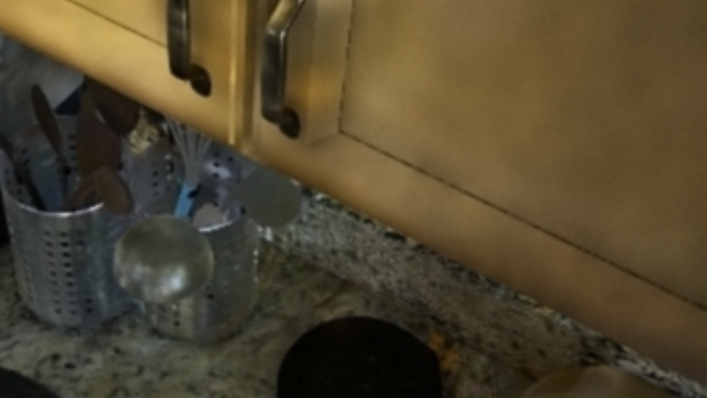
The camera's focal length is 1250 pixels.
State how much farther from the camera the silver ladle near (156,247) is than point (614,114). Give it in centimeters. Round it. Spell it out.
Forty-four centimetres
How far back from the lens is the small black skillet near (345,387), in centimeters? Round it. Spell it out.
One hundred twenty-two centimetres
Now determine: the serving spoon near (267,188) or point (385,371), which is farther from the camera?
Point (385,371)
Which of the dark wooden spoon near (44,118) or point (694,213) is the shorter distance from the camera?
Point (694,213)
closer to camera: point (142,56) or point (678,227)?
Point (678,227)
Give the depth of point (273,78) relative to the camera. Give it in centimeters. Round it. Spell it out.
Sixty-three centimetres
